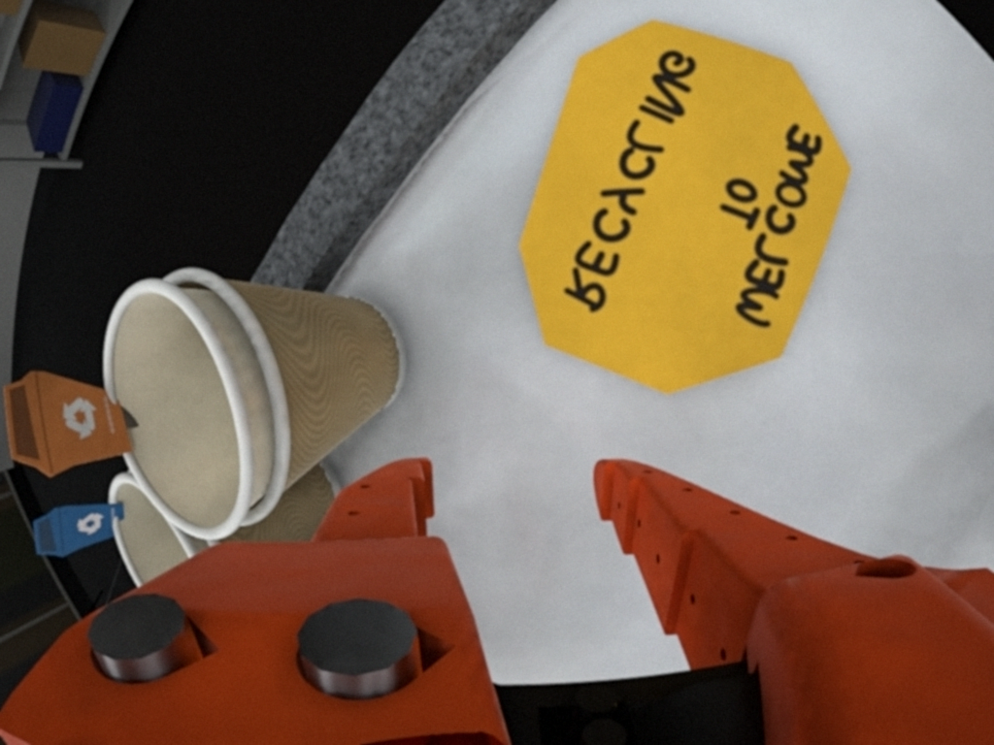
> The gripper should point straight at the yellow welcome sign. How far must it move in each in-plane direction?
Right by 5.7 cm and up by 6.3 cm.
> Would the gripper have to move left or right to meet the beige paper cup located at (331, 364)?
Left.
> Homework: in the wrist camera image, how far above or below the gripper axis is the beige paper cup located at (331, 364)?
Up by 1.1 cm.
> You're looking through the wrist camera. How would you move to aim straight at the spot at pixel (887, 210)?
Right by 13.1 cm and up by 6.7 cm.
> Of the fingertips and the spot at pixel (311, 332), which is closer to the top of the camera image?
The spot at pixel (311, 332).
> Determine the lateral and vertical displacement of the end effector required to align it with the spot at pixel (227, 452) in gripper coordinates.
Left by 10.5 cm and down by 2.5 cm.
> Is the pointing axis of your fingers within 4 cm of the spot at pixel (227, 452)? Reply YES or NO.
NO.
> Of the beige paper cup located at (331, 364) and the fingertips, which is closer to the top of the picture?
The beige paper cup located at (331, 364).
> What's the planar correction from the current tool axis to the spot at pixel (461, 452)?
Left by 1.8 cm and down by 3.6 cm.
